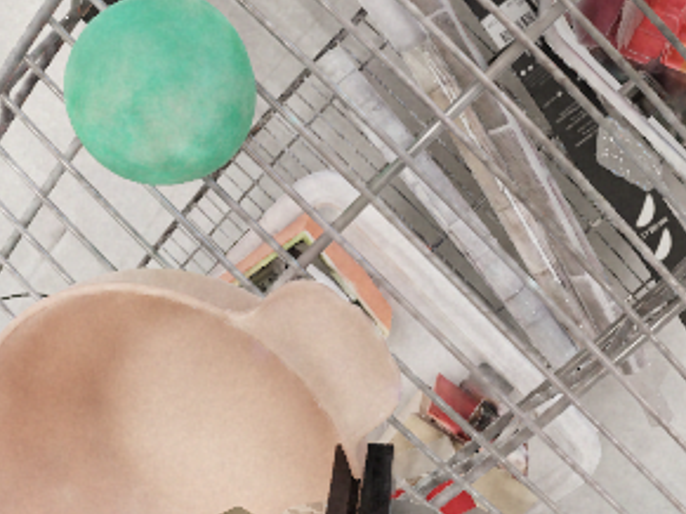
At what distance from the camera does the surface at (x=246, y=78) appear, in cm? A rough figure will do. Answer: Around 22 centimetres
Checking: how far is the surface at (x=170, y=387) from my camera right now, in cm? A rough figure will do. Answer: Around 23 centimetres
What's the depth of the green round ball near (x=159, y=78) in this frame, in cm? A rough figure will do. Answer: Around 20 centimetres
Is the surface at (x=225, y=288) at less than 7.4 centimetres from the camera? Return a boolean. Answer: False
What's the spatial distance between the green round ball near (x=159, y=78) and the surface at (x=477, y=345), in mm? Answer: Around 549 millimetres
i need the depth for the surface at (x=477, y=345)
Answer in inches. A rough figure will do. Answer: Around 27 inches
